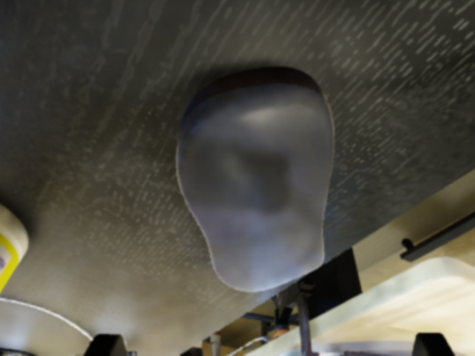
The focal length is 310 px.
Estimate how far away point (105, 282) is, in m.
0.302
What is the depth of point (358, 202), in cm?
22.5
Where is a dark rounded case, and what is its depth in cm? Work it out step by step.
Location: (267, 203)
Endpoints: (177, 179), (329, 179)
Size in pixels = 329 - 177 = 152 px
Physical size: about 7.3 cm
Depth = focal length * physical size / size in pixels = 310 * 7.3 / 152 = 14.9 cm
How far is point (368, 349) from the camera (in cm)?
34.7
